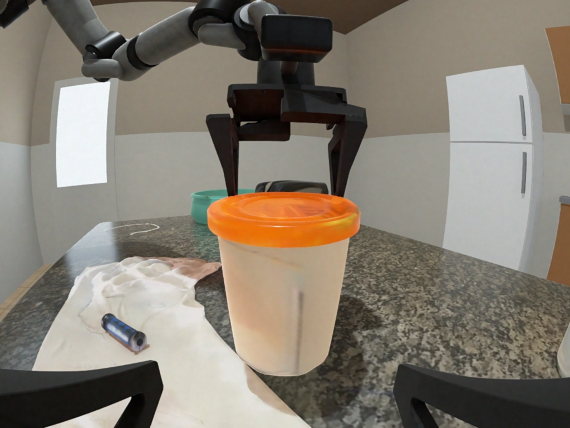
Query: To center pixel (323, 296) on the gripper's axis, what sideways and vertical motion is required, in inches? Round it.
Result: 1in right / 1in up
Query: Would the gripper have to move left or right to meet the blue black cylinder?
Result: Left
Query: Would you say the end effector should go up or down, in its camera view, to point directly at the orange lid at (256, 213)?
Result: Up
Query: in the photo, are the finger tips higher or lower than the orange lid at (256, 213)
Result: Lower
